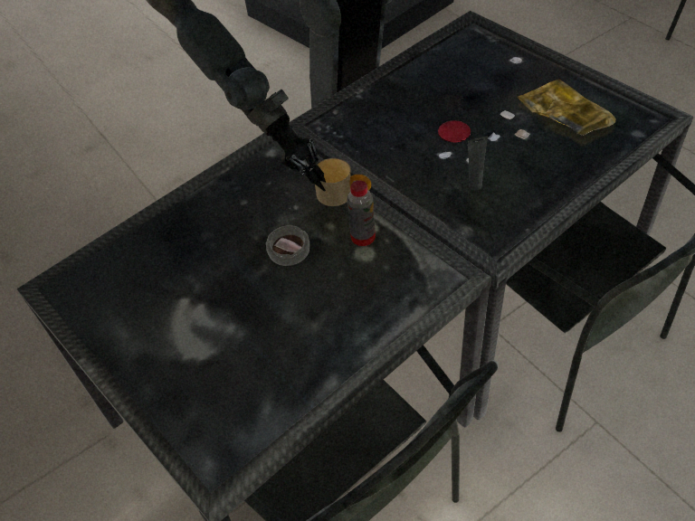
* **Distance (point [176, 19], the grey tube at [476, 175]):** 2.7 ft
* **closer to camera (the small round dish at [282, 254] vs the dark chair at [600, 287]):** the small round dish
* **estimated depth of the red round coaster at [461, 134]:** 6.6 ft
